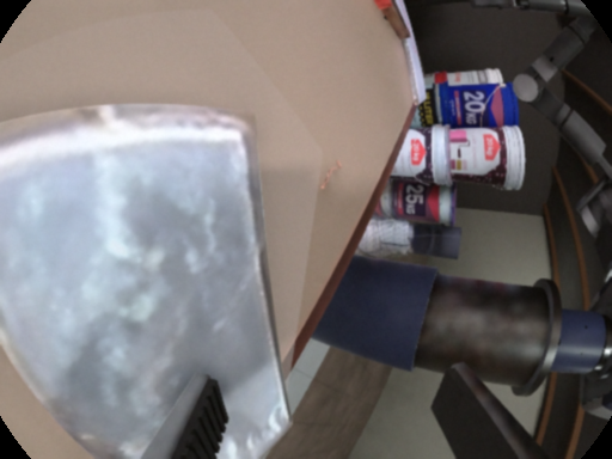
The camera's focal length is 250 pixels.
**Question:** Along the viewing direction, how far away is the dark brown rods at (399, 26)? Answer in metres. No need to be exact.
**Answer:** 0.21 m

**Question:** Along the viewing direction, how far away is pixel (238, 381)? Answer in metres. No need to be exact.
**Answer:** 0.08 m

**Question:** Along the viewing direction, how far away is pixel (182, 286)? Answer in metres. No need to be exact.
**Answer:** 0.06 m

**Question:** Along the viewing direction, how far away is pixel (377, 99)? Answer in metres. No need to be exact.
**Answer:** 0.17 m

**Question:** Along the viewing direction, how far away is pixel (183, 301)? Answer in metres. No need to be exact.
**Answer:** 0.06 m

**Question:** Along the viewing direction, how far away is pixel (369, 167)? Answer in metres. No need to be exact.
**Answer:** 0.17 m

